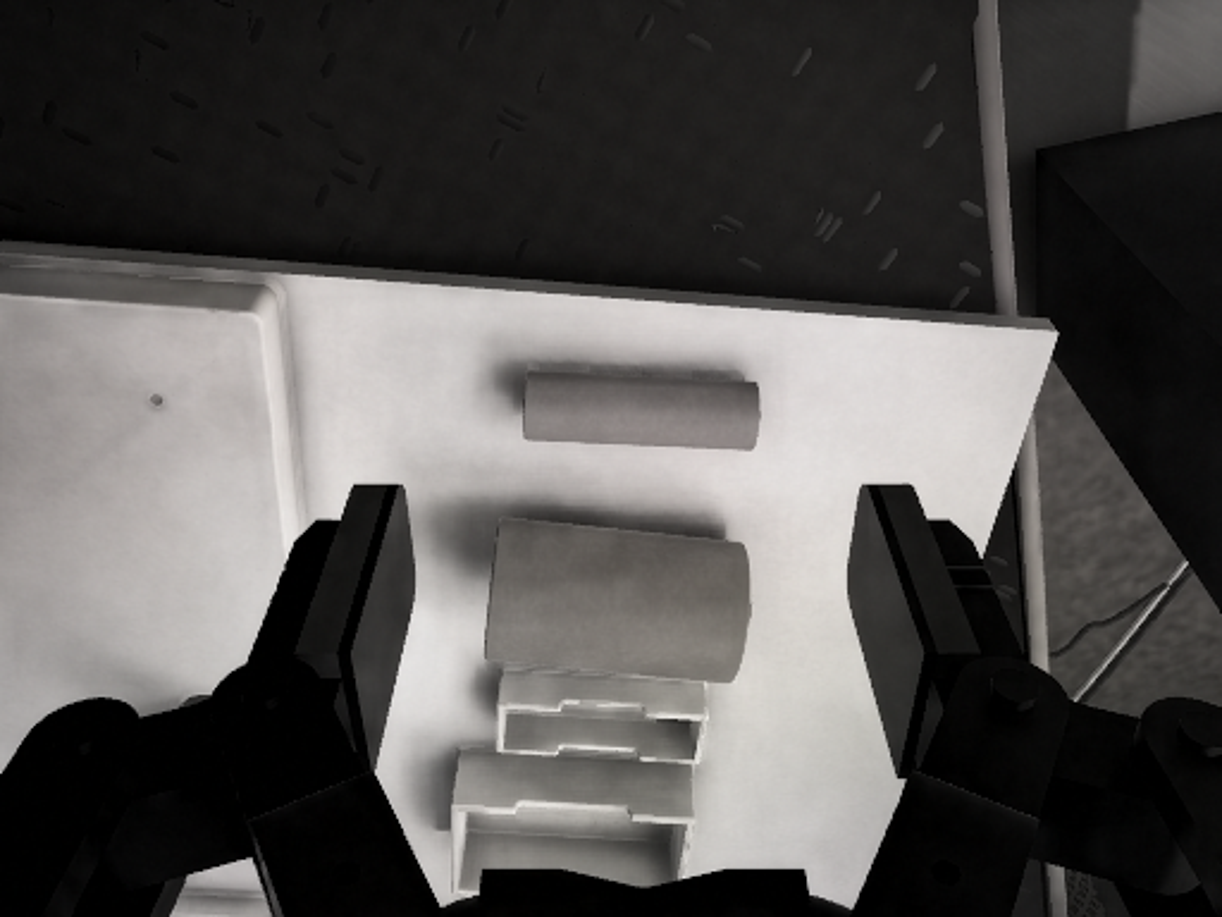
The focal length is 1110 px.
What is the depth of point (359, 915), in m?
0.095
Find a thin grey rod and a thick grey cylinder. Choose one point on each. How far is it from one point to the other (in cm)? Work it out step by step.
Thin grey rod: at (702, 409), depth ~ 23.4 cm
Thick grey cylinder: at (562, 583), depth ~ 24.3 cm
Difference in the image plane ~ 4.8 cm
Depth difference = 24.3 - 23.4 = 0.9 cm
Straight-line distance = sqrt(difference in the image plane**2 + depth difference**2) = sqrt(4.8**2 + 0.9**2) = 4.9 cm
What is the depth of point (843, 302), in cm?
24.2
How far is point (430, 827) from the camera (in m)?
0.333
